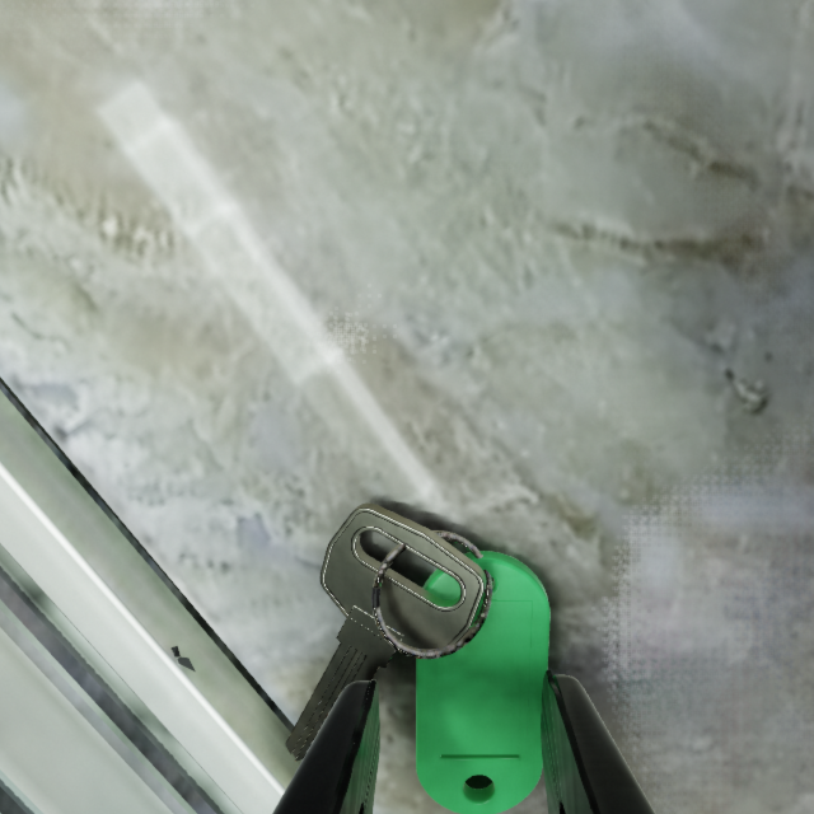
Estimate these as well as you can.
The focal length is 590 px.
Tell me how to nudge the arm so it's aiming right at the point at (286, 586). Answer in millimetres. 29 to the left, 14 up
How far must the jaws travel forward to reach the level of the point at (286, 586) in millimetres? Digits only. 14
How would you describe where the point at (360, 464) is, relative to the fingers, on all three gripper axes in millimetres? 15 to the left, 35 up, 18 forward
